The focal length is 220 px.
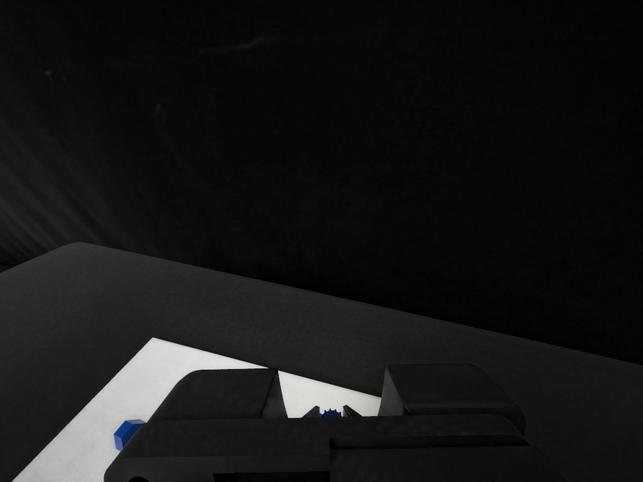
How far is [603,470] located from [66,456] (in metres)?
0.44

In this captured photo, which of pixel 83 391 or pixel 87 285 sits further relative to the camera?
pixel 87 285

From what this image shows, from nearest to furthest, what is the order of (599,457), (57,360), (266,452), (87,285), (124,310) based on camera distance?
1. (266,452)
2. (599,457)
3. (57,360)
4. (124,310)
5. (87,285)

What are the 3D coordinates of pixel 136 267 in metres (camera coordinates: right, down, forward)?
(-0.345, 0.049, 0.415)

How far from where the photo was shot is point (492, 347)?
0.26 m

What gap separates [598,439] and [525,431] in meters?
0.06

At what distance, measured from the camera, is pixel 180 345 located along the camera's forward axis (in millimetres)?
271

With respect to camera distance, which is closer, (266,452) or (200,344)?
(266,452)

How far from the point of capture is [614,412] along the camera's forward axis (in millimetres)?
205

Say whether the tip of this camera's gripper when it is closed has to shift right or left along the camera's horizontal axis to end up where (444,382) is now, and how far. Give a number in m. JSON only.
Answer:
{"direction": "right", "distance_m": 0.017}

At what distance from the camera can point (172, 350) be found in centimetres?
26.6

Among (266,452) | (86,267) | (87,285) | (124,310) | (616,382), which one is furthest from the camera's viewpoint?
(86,267)

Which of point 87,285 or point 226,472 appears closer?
point 226,472

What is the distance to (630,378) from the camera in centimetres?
22.9

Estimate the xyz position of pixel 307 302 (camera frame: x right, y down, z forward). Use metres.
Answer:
(-0.020, 0.091, 0.329)

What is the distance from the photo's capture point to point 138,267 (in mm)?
413

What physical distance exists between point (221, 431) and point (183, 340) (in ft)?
1.03

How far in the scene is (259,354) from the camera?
0.26 meters

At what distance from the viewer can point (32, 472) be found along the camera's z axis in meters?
0.18

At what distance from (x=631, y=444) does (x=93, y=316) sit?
60.8 cm

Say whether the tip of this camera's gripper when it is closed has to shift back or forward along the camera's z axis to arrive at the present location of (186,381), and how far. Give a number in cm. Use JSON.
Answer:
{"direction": "back", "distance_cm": 8.9}

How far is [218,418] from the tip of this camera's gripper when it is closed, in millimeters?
124

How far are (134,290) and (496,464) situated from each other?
1.546 ft

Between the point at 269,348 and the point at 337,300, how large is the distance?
0.372ft

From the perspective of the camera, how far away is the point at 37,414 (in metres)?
0.22

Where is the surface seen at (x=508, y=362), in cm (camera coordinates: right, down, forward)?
(20.8, 13.5, 24.6)

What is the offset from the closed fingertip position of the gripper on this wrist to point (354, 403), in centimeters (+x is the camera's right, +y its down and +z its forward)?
(2.6, 5.4, 8.1)
